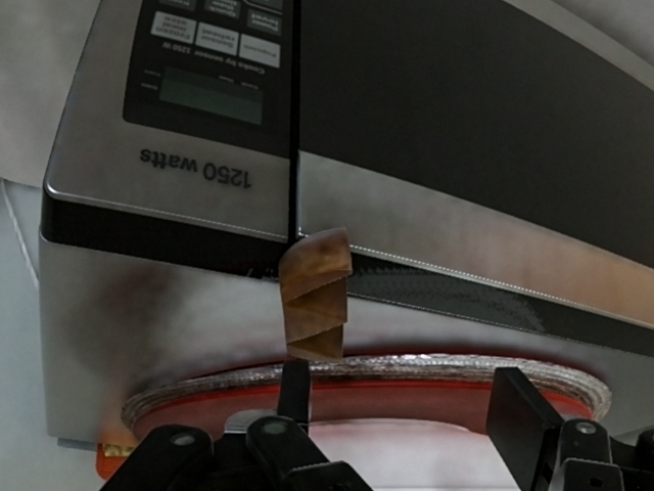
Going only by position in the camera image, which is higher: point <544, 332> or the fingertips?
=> Point <544, 332>
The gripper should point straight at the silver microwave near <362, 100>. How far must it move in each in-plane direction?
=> 0.00 m to the left and 0.09 m up
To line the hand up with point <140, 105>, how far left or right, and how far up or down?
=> 0.09 m to the left and 0.08 m up
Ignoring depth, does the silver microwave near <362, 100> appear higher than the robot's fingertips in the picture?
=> Yep
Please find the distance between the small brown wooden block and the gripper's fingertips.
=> 0.05 m
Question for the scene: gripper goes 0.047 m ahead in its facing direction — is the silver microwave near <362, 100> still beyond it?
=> Yep
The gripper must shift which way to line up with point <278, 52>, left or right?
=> Left
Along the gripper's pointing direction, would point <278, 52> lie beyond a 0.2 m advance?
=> Nope
